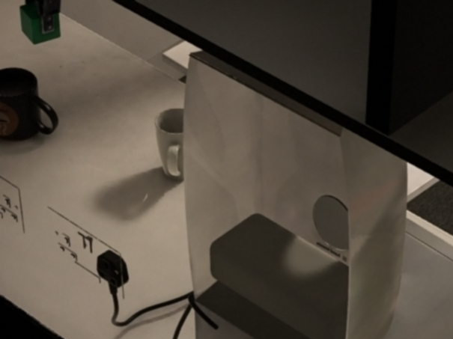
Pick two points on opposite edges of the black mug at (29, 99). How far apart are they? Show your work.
Actual size ≈ 11.3 cm
Opposite edges: (29, 71), (29, 139)
Apparent size = 139 - 71 = 68 px
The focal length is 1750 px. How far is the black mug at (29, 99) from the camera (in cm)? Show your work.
Depth = focal length × actual size / apparent size = 1750 × 11.3 / 68 = 290.8 cm
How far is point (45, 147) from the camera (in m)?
2.919
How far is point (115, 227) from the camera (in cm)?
276.9
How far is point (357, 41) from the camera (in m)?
1.968
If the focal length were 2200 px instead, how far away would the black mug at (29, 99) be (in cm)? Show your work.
Depth = focal length × actual size / apparent size = 2200 × 11.3 / 68 = 365.6 cm
